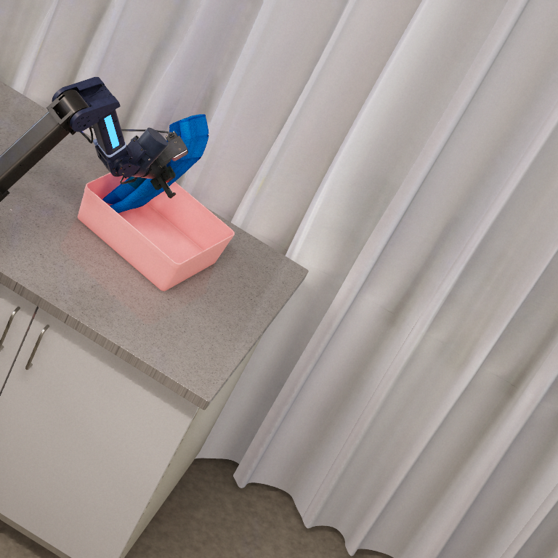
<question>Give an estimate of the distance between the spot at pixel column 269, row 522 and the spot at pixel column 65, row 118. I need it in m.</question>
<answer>1.63 meters</answer>
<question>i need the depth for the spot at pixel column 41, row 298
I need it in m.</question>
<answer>4.21 meters</answer>
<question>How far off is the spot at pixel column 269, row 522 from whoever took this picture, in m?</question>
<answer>5.12 meters</answer>
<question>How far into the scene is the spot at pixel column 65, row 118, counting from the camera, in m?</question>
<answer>3.92 meters</answer>
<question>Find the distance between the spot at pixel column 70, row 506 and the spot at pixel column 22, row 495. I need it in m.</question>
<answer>0.13 meters</answer>
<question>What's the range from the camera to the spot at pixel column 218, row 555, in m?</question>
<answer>4.96 meters</answer>
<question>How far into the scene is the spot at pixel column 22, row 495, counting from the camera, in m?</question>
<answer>4.58 meters</answer>
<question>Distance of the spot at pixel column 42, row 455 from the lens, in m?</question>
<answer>4.49 meters</answer>
